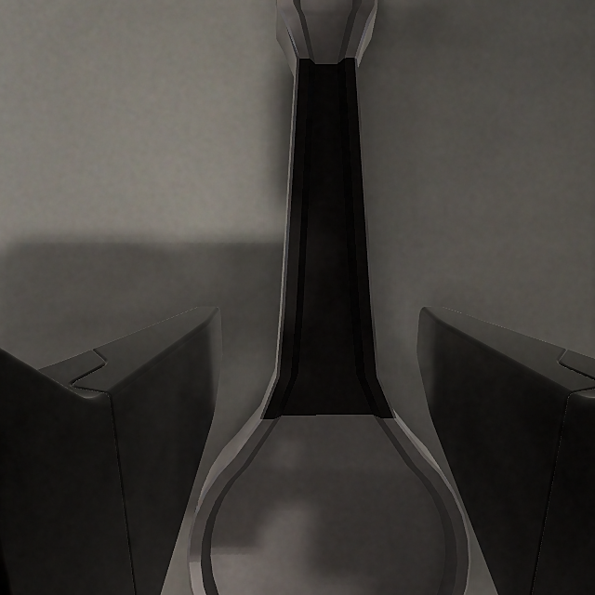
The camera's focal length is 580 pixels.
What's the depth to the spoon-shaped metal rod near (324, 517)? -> 114 mm
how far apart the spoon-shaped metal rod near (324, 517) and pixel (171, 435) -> 47 mm
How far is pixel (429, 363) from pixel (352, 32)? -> 63 mm
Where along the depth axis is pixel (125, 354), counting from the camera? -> 75 mm
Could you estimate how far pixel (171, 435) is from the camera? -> 80 mm
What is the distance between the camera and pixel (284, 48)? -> 120 mm
